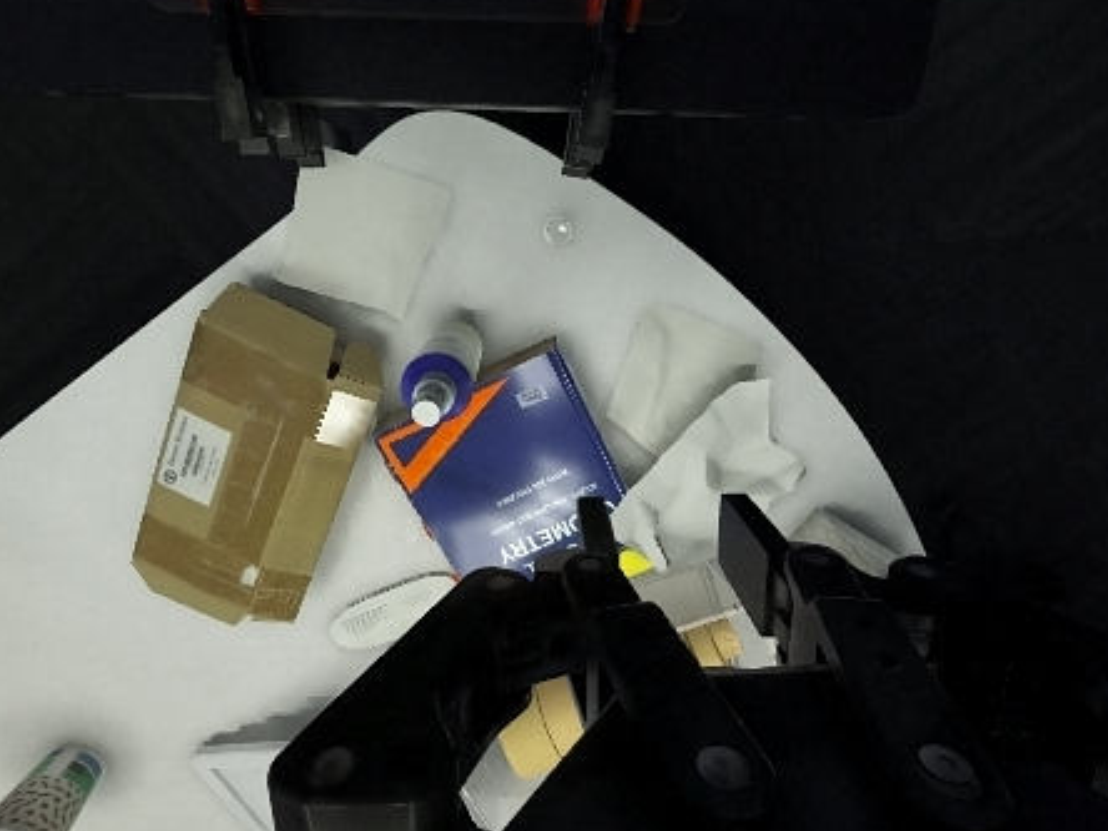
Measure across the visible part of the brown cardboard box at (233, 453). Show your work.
True span ≈ 15.5 cm
Endpoints: (167, 429), (341, 494)
Span in pixels = √((341 - 167)² + (494 - 429)²) = 186 px
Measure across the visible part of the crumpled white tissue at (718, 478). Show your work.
True span ≈ 17.3 cm
Endpoints: (641, 556), (768, 429)
Span in pixels = √((768 - 641)² + (556 - 429)²) = 180 px
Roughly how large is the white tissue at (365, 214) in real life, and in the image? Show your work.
True span ≈ 11.6 cm
Endpoints: (339, 299), (380, 167)
Span in pixels = √((380 - 339)² + (299 - 167)²) = 138 px
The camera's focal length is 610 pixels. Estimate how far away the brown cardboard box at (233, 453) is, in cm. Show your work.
Distance = focal length · true span / span in pixels = 610 · 15.5 / 186 = 50.8 cm
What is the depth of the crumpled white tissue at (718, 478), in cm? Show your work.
Distance = focal length · true span / span in pixels = 610 · 17.3 / 180 = 58.6 cm
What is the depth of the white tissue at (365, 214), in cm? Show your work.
Distance = focal length · true span / span in pixels = 610 · 11.6 / 138 = 51.3 cm
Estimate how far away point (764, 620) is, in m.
0.14
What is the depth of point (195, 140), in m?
1.13
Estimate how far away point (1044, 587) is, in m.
1.48
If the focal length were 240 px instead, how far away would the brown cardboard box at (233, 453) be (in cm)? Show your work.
Distance = focal length · true span / span in pixels = 240 · 15.5 / 186 = 20.0 cm
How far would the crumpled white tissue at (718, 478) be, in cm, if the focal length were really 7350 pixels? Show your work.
Distance = focal length · true span / span in pixels = 7350 · 17.3 / 180 = 706.4 cm
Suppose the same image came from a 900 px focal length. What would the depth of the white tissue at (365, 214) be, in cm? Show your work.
Distance = focal length · true span / span in pixels = 900 · 11.6 / 138 = 75.7 cm
